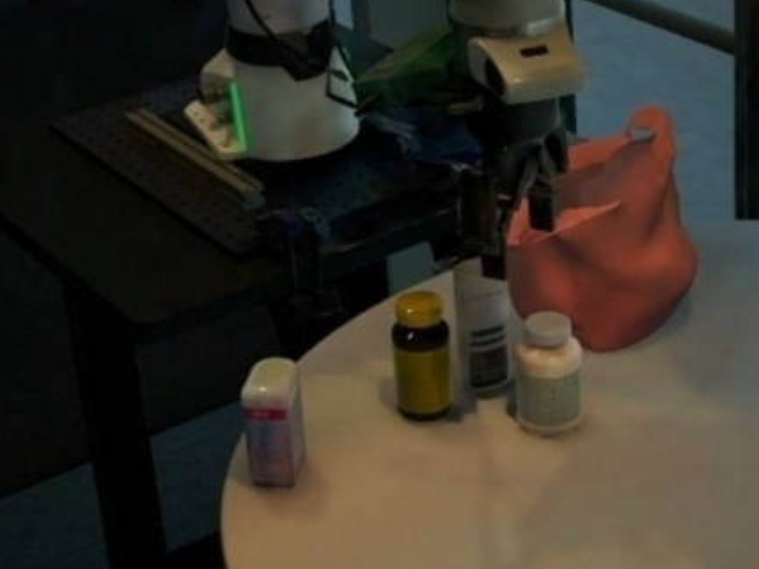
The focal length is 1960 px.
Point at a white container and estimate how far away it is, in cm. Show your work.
Position in the image: (477, 318)
Opposite edges: (455, 343), (508, 341)
Size in pixels = sqrt((508 - 455)^2 + (343 - 341)^2) = 53 px
Real size ≈ 4.7 cm
Distance = focal length * real size / size in pixels = 1960 * 4.7 / 53 = 173.8 cm
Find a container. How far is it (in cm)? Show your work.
Position in the image: (545, 392)
Opposite edges: (547, 345), (551, 434)
Size in pixels = sqrt((551 - 547)^2 + (434 - 345)^2) = 89 px
Real size ≈ 7.9 cm
Distance = focal length * real size / size in pixels = 1960 * 7.9 / 89 = 174.0 cm
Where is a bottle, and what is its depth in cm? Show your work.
Position in the image: (415, 374)
Opposite edges: (394, 372), (452, 369)
Size in pixels = sqrt((452 - 394)^2 + (372 - 369)^2) = 58 px
Real size ≈ 4.9 cm
Distance = focal length * real size / size in pixels = 1960 * 4.9 / 58 = 165.6 cm
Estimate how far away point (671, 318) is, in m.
1.816
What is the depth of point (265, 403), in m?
1.571
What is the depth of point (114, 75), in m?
2.507
